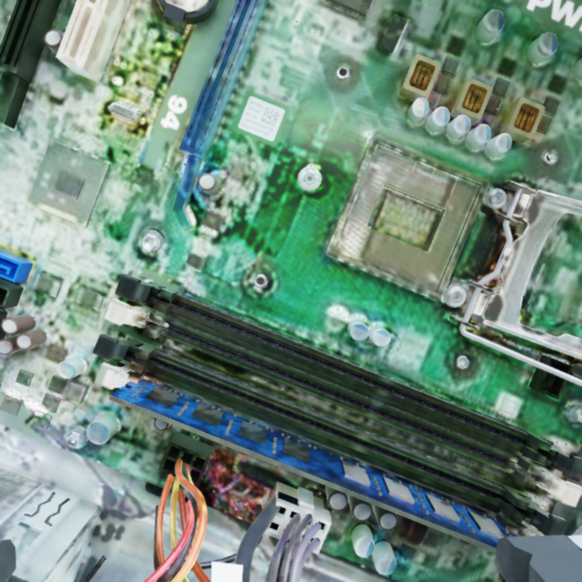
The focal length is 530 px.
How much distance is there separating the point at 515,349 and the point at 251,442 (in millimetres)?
96

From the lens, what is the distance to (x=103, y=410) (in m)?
0.185

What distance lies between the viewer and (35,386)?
18.5 cm

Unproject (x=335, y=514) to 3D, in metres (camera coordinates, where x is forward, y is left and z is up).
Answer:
(0.187, -0.016, -0.078)

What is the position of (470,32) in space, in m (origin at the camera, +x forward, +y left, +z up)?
(0.178, -0.060, 0.086)

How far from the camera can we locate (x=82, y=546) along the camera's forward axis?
189 millimetres

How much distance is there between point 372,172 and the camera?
17.8cm

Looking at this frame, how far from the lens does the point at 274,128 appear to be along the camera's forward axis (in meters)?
0.179

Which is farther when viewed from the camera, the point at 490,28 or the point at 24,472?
the point at 24,472

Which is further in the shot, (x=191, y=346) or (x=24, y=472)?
(x=24, y=472)

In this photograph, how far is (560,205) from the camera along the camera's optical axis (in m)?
0.172

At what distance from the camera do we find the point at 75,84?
0.588 feet

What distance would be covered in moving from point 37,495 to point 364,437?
116mm

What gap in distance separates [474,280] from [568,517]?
3.82 inches

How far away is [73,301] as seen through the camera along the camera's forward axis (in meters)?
0.183

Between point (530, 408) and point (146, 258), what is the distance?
14.2 centimetres

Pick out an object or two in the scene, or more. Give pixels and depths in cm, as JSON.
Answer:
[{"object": "memory module", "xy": [258, 440], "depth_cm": 16.1}]
